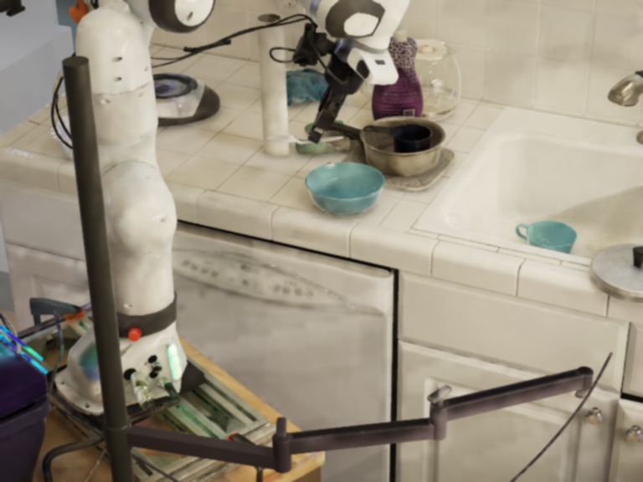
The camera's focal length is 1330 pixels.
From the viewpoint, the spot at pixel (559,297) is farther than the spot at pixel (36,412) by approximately 0.3 m.
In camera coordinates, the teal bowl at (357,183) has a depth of 2.5 m.
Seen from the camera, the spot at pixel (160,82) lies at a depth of 2.8 m.
